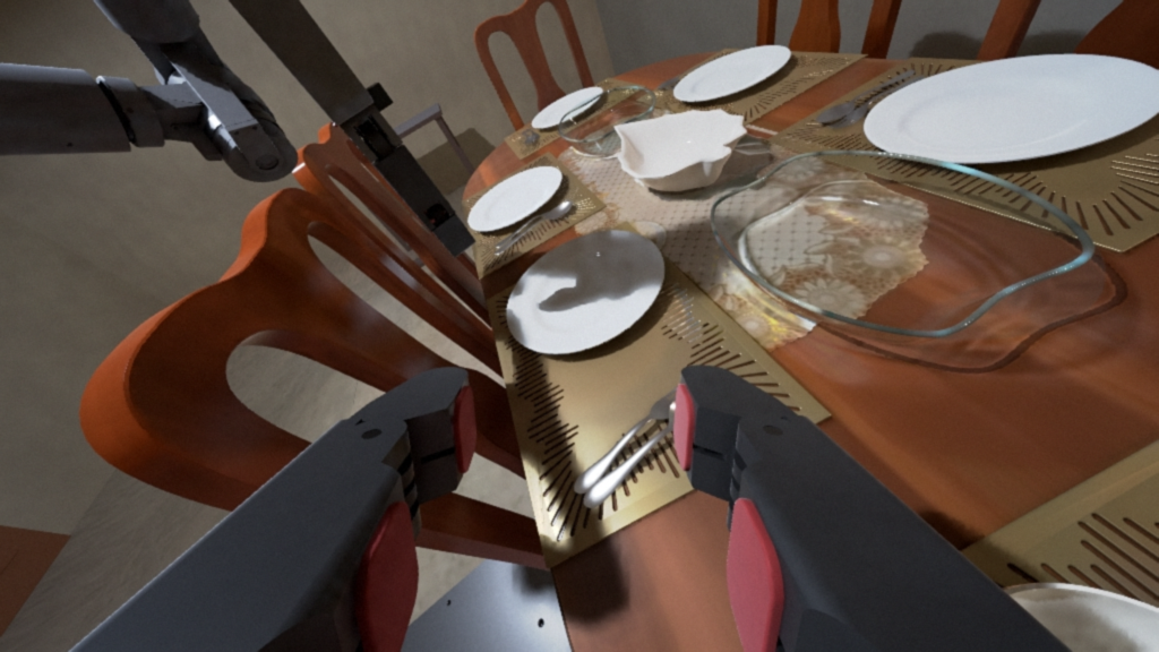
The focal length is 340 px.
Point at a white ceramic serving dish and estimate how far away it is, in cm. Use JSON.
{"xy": [695, 155], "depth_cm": 68.3}
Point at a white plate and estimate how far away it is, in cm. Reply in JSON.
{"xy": [740, 75], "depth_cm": 84.5}
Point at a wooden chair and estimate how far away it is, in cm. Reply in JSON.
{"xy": [144, 387], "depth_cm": 17.3}
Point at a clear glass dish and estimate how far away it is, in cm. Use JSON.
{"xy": [873, 231], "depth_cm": 41.8}
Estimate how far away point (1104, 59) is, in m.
0.429
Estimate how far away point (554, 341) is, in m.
0.487
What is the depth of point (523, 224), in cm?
78.7
